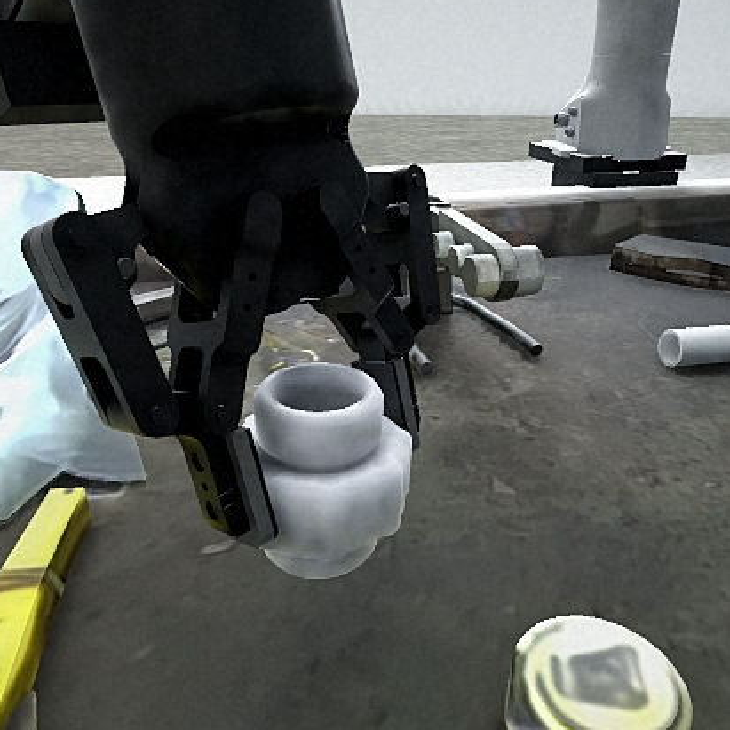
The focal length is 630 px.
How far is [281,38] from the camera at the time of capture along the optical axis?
0.160 m

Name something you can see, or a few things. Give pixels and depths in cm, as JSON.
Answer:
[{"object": "grey pipe welding heater", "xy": [524, 274], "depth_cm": 46.1}, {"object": "white union fitting", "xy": [350, 485], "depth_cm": 19.3}]

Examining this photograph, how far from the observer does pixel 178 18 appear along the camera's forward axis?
0.504ft

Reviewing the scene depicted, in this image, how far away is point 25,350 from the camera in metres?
0.433

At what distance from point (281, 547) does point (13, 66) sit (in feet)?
0.564

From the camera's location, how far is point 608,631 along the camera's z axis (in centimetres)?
24.0

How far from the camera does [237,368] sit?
18.0 centimetres

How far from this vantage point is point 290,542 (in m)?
0.198

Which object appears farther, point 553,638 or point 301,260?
point 553,638

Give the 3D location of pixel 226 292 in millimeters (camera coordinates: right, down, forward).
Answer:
(-38, -20, 174)

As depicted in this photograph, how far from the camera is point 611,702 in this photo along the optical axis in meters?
0.213

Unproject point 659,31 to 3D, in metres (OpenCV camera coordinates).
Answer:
(0.409, -0.463, 0.867)

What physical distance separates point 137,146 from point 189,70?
25mm

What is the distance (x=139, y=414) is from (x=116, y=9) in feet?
0.329

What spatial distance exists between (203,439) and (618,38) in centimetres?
94.2

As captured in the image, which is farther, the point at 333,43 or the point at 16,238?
the point at 16,238

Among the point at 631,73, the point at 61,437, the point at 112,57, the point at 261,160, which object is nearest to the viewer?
the point at 112,57

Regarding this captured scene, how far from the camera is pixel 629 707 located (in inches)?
8.31
